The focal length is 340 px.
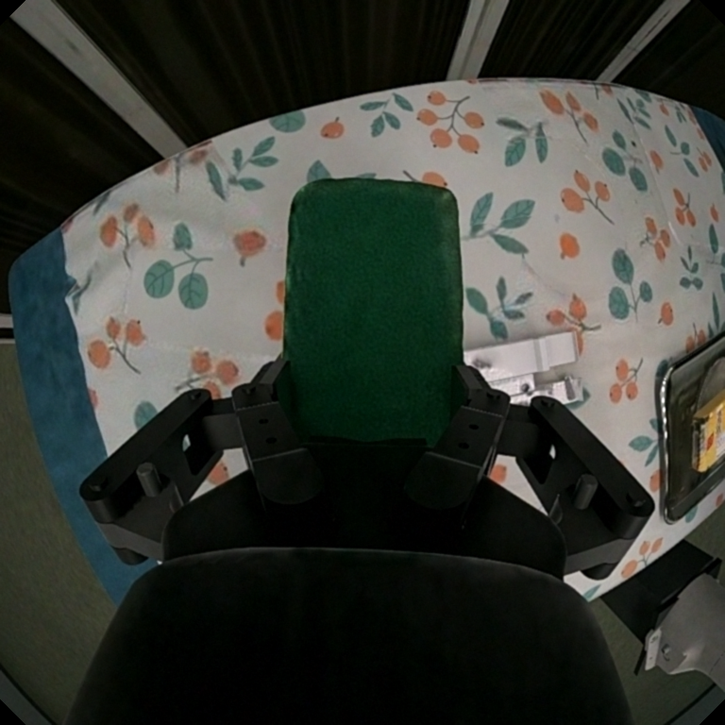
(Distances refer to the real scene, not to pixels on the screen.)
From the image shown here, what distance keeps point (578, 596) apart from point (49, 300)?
0.46 m

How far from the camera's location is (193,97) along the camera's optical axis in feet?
1.33

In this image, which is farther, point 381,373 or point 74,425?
point 74,425

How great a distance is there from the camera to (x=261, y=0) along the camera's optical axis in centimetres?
23.4

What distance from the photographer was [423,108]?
0.26 meters

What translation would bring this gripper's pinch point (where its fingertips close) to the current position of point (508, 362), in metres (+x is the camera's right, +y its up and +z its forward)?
(0.109, 0.004, 0.095)

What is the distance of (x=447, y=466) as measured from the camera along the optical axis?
6.3 cm

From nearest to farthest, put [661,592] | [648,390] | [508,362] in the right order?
[508,362]
[648,390]
[661,592]

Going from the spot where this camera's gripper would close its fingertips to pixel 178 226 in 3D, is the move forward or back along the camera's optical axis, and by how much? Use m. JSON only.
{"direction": "forward", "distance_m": 0.112}

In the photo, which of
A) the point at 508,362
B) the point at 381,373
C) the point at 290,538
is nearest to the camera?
the point at 290,538

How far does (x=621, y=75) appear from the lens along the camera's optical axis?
47.3 centimetres

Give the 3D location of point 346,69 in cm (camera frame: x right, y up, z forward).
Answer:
(-2.4, 45.4, 39.1)

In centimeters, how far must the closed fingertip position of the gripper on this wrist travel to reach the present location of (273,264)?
16.1

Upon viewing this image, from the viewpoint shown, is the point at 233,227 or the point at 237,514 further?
the point at 233,227

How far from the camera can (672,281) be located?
26.5cm

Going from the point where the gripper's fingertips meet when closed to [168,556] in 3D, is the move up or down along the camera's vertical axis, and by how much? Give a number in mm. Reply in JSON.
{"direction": "down", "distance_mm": 31}

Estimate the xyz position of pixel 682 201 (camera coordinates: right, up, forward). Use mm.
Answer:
(406, 204, 261)

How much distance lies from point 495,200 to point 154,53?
1.684 ft

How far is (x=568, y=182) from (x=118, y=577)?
2.187 ft

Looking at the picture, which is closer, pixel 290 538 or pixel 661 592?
pixel 290 538

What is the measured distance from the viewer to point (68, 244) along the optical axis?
264mm

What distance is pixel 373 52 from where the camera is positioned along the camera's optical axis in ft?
1.16

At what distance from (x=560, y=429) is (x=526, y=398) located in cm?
17.9

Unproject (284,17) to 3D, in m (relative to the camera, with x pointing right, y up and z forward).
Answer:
(-0.101, 0.448, 0.271)

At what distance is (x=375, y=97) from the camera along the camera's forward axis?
25.9cm

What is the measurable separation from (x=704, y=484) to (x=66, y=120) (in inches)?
41.50

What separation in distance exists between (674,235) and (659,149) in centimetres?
12.7
